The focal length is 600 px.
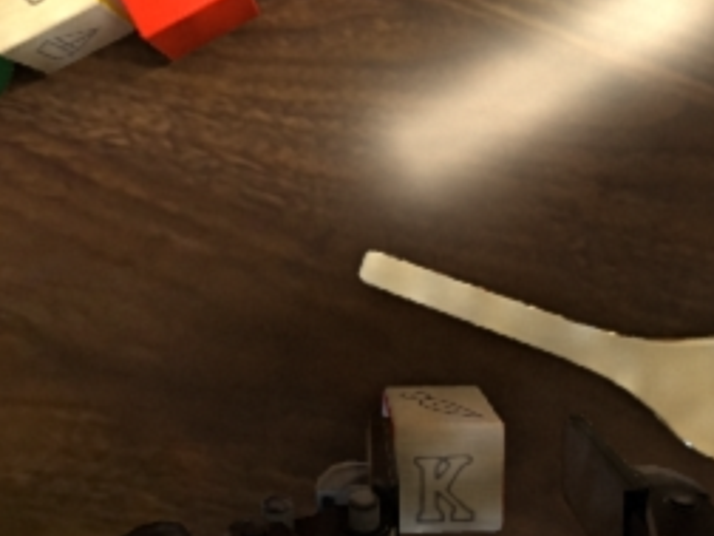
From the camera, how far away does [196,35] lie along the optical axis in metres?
0.160

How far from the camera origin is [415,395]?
0.599ft

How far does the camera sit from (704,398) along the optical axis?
192mm

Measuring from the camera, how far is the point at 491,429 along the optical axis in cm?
16.3

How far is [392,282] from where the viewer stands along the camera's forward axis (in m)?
0.182

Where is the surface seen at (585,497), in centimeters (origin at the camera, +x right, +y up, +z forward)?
(5.5, -5.4, 15.0)

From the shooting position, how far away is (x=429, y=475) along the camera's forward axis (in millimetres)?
164

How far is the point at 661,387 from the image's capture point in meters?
0.188

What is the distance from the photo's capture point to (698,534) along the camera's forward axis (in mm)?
111

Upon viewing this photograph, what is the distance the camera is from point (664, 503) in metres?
0.121
